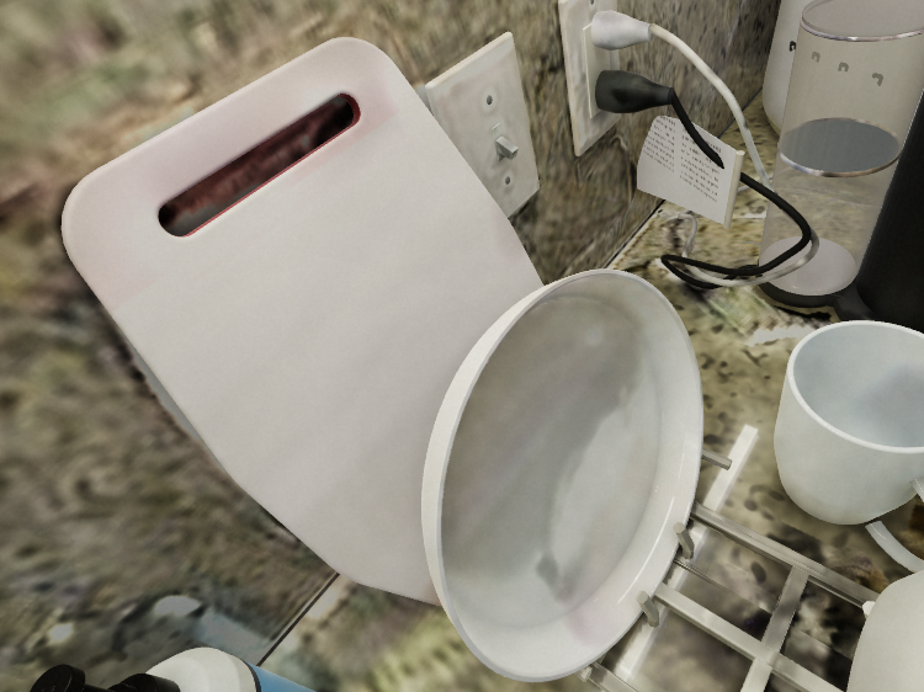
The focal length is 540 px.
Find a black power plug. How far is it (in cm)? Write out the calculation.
Pixel: (616, 90)
Edges: (595, 91), (671, 91)
Apparent size = 671 - 595 = 76 px
Actual size ≈ 6.1 cm
Distance = focal length × actual size / apparent size = 540 × 6.1 / 76 = 43.3 cm
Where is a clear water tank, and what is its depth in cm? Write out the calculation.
Pixel: (849, 144)
Edges: (782, 121), (896, 162)
Apparent size = √((896 - 782)² + (162 - 121)²) = 121 px
Actual size ≈ 8.5 cm
Distance = focal length × actual size / apparent size = 540 × 8.5 / 121 = 37.9 cm
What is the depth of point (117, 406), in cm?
23.8
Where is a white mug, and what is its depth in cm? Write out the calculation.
Pixel: (876, 427)
Edges: (862, 523), (894, 325)
Apparent size = √((894 - 862)² + (523 - 325)²) = 201 px
Actual size ≈ 12.4 cm
Distance = focal length × actual size / apparent size = 540 × 12.4 / 201 = 33.3 cm
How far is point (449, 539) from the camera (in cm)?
24.9
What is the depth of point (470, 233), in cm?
32.4
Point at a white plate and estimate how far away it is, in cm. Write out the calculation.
Pixel: (509, 496)
Edges: (505, 676), (616, 269)
Apparent size = √((616 - 505)² + (676 - 269)²) = 422 px
Actual size ≈ 21.3 cm
Distance = focal length × actual size / apparent size = 540 × 21.3 / 422 = 27.3 cm
